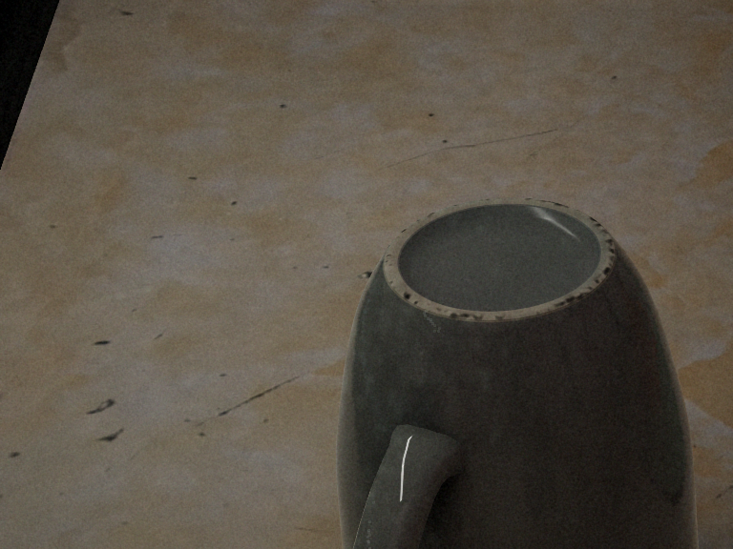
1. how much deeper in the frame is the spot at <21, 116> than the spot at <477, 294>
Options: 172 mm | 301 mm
301 mm
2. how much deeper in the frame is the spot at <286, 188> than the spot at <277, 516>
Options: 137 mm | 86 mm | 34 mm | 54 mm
137 mm
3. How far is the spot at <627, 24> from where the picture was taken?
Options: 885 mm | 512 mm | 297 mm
885 mm
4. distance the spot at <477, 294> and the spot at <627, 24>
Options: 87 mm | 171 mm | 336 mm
336 mm
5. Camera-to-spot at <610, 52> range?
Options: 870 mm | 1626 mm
870 mm
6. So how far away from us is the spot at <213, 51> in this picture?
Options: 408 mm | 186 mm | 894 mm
894 mm
